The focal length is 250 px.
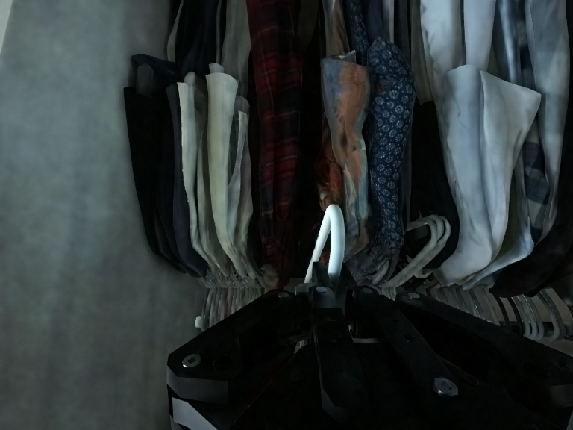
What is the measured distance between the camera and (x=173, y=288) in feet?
1.691

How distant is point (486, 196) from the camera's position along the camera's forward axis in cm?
36.8

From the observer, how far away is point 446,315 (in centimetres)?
10.4

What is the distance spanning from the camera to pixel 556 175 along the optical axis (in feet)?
1.172

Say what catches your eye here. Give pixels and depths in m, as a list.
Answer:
- empty white hanger [335, 211]: 0.142 m
- red plaid shirt [274, 220]: 0.425 m

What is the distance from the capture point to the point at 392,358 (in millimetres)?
81

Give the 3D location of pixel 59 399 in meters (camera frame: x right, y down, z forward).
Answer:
(-0.249, 0.202, 0.278)

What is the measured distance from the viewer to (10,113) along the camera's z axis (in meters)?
0.238

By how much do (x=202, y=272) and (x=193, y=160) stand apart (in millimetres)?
213

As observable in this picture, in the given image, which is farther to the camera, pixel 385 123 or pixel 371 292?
pixel 385 123

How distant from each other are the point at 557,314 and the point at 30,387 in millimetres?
848

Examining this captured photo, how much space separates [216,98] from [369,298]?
0.378 m

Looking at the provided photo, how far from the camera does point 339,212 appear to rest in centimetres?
14.2

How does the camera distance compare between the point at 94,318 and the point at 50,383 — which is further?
the point at 94,318

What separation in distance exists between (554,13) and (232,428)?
505mm

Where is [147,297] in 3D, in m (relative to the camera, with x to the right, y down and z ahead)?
(-0.237, 0.140, 0.432)

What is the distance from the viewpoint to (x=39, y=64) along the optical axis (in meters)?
0.264

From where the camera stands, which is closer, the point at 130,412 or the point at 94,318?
the point at 94,318
